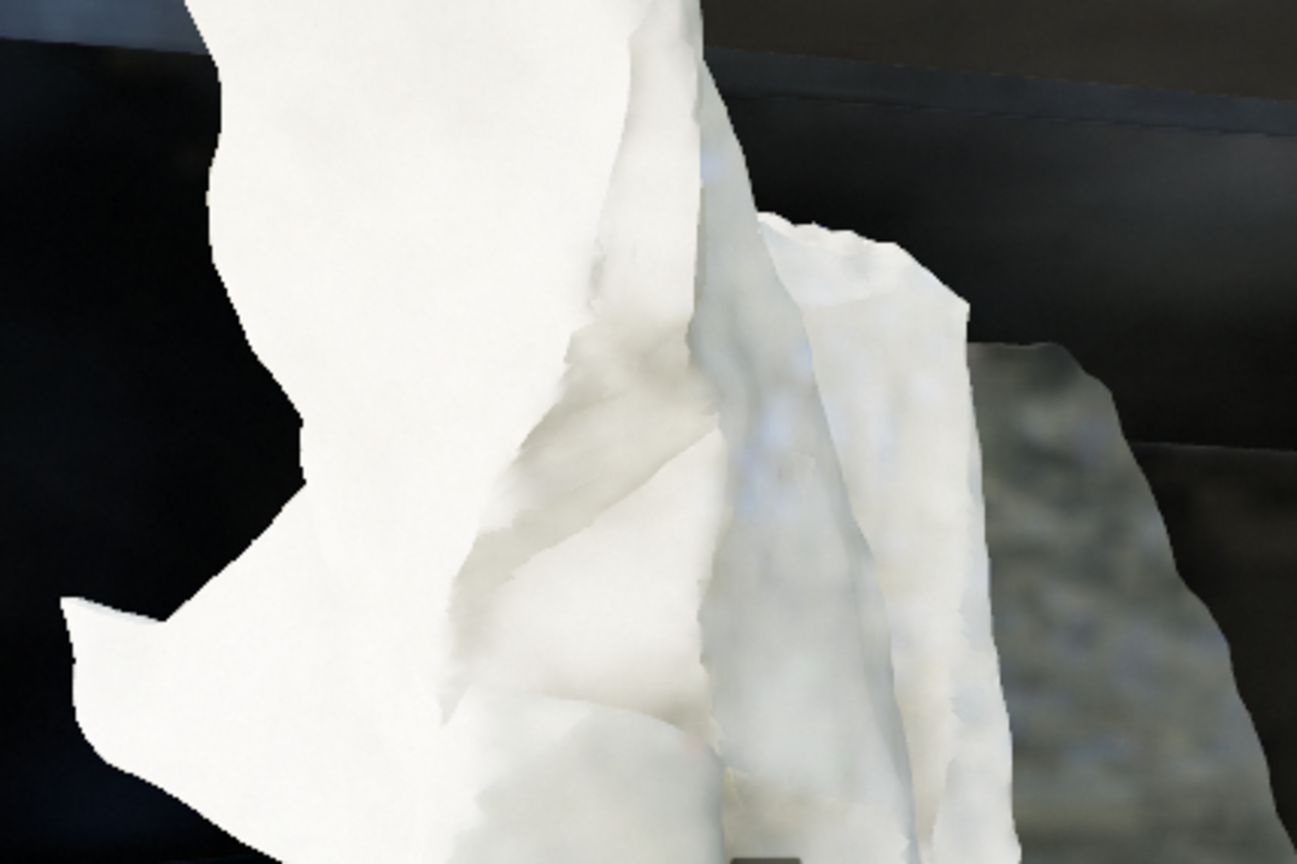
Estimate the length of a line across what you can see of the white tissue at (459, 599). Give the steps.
Actual span ≈ 11.8 cm
Edges: (180, 799), (923, 268)
Span in the image = √((923 - 180)² + (799 - 268)²) = 913 px
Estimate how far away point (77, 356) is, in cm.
51.4
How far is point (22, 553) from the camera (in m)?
0.605
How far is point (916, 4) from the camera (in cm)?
42.6
